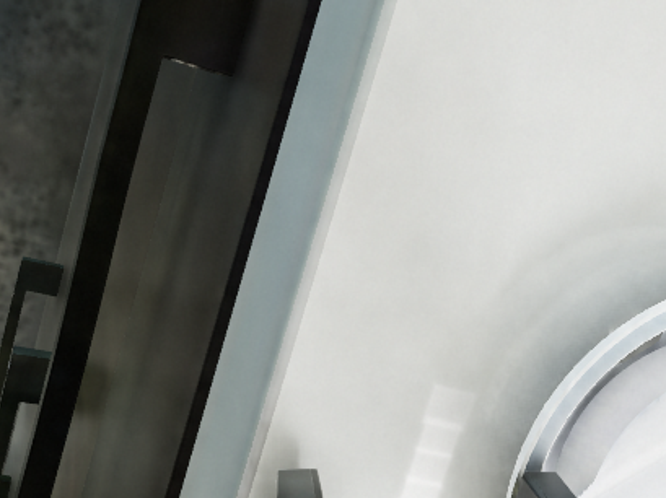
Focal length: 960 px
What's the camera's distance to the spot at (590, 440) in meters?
0.175 metres
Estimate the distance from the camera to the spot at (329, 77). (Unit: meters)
0.174 metres
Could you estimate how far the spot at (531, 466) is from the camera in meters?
0.167 metres
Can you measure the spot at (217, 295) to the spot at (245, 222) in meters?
0.019 metres
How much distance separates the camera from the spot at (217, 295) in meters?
0.214 metres
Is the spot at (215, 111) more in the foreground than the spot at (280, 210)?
No
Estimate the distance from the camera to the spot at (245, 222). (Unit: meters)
0.207 metres
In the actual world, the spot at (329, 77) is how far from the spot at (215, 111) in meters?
0.108 metres
